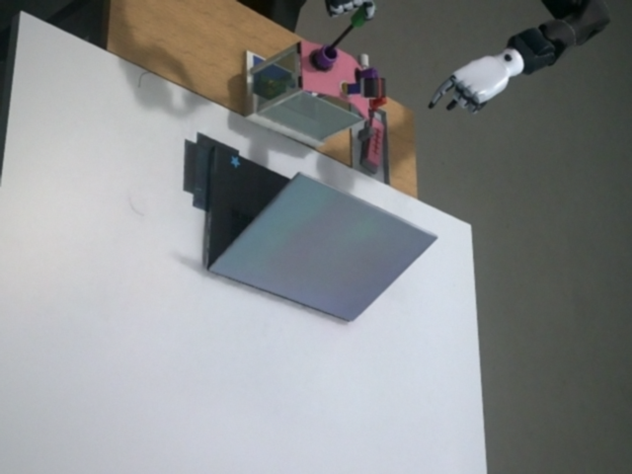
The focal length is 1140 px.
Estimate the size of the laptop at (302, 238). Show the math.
Physical size: about 39.8 cm
Edges: (209, 205), (401, 274)
Size in the image = sqrt((401 - 209)^2 + (274 - 205)^2) = 204 px
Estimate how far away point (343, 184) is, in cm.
237.2
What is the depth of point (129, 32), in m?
2.04
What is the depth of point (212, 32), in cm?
220.9
